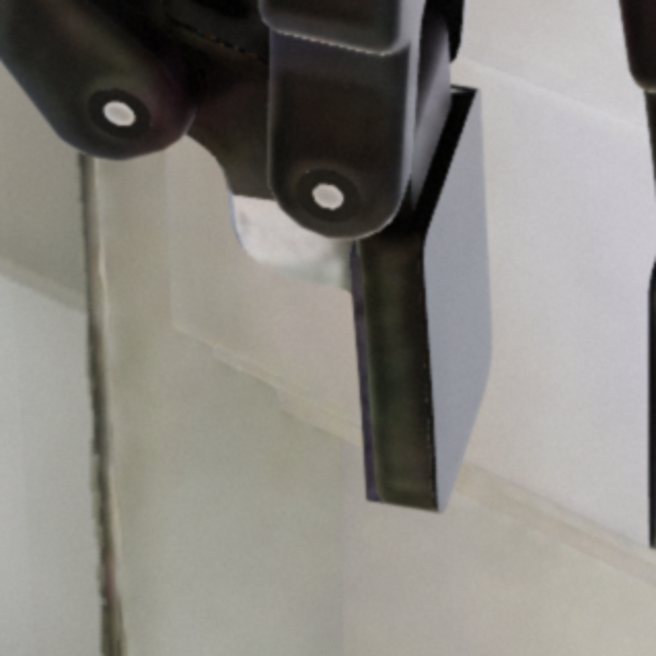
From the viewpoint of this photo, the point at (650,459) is 39.5 cm away.
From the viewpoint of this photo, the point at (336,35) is 35.9 cm away.
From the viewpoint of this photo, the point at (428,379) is 39.6 cm away.
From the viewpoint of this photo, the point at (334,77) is 36.8 cm away.
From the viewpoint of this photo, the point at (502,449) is 58.4 cm away.
